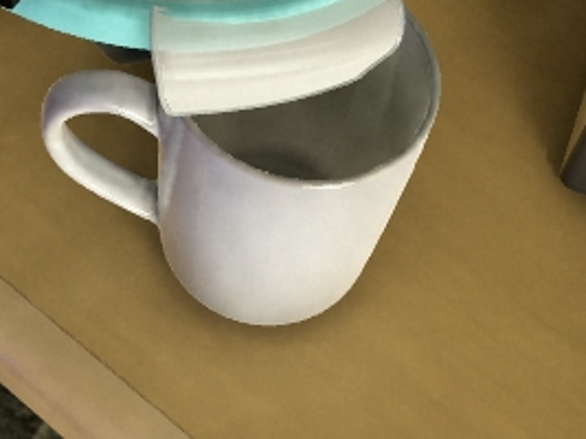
Find the distance between the tall mug near (257,178) and the camera.
[A] 380 millimetres
[B] 241 millimetres
A
Estimate the distance between the camera and the surface at (64,222).
[A] 501 millimetres
[B] 347 millimetres
A
How far off is the surface at (323,106) from the tall mug near (257,178)?
[A] 52 millimetres
[B] 236 millimetres
[C] 25 millimetres
[D] 111 millimetres
D
If I'm looking through this camera, how far away is the surface at (262,148)?
[A] 516 millimetres
[B] 844 millimetres
[C] 1381 millimetres
[D] 315 millimetres
A
Tell me how far it is between the surface at (205,415) and the surface at (536,418).
[A] 418 millimetres
[B] 230 millimetres
[C] 760 millimetres
[D] 126 millimetres
D
